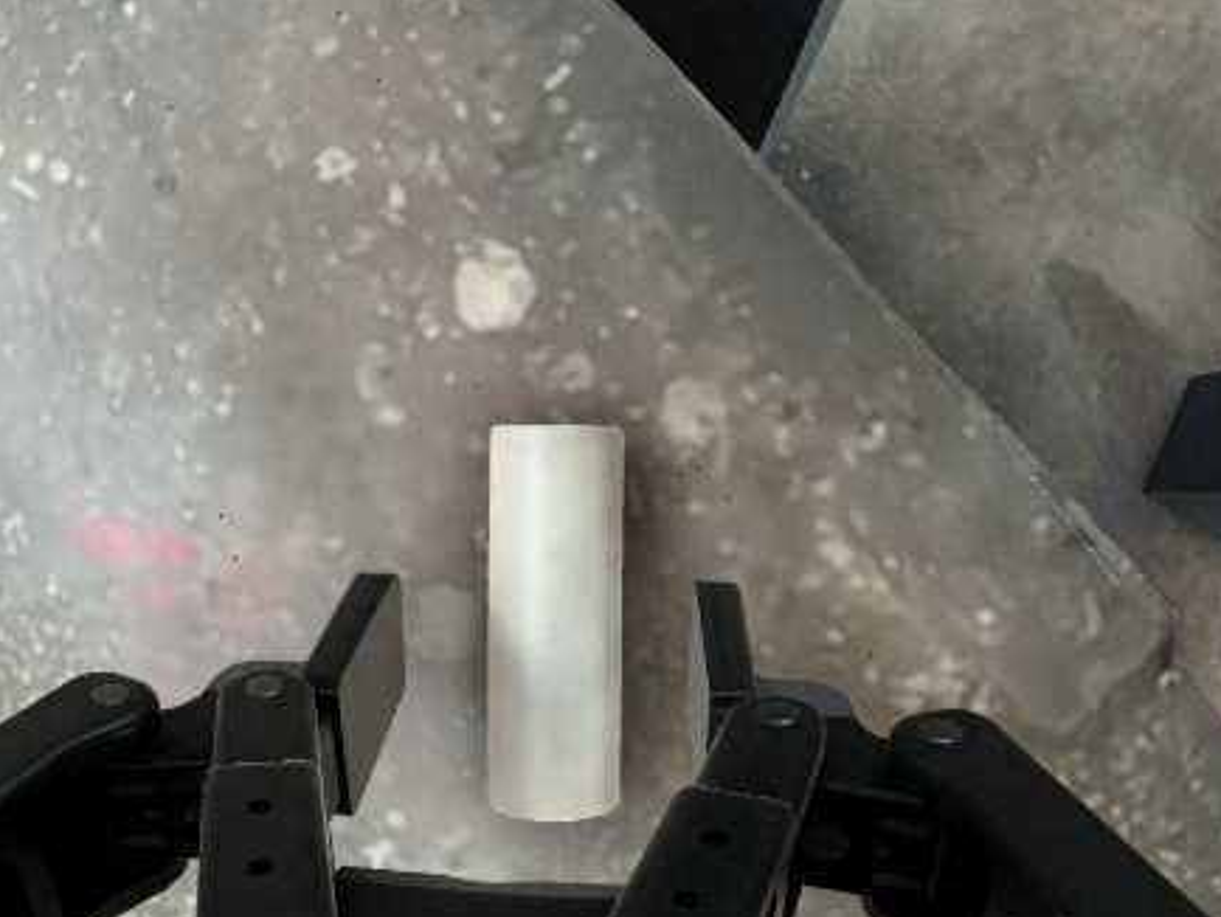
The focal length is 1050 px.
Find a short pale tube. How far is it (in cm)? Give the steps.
Location: (566, 485)
Opposite edges: (489, 623), (621, 623)
Apparent span = 621 - 489 = 132 px
Actual span ≈ 2.1 cm
Depth = focal length * actual span / apparent span = 1050 * 2.1 / 132 = 16.7 cm
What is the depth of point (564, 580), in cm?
16.1
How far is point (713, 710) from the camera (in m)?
0.123
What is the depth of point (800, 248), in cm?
19.1
